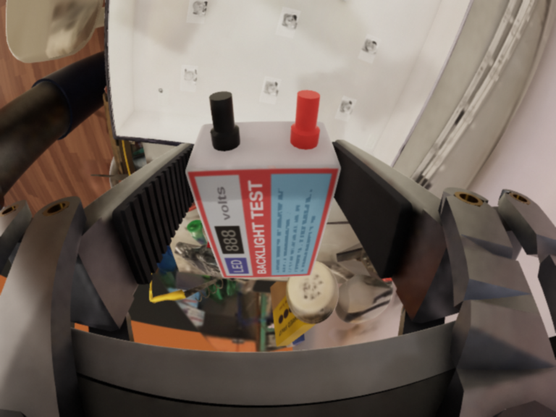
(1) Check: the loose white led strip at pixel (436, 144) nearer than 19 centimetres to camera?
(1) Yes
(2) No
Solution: (2)
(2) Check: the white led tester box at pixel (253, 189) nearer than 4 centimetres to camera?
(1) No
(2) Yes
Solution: (1)
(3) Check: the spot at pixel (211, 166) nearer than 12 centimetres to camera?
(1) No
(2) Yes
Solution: (2)
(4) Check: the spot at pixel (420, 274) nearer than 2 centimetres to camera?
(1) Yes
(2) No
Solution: (2)
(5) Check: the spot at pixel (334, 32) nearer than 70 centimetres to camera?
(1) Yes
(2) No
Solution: (1)
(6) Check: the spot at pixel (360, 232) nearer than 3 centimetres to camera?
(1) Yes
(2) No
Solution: (2)
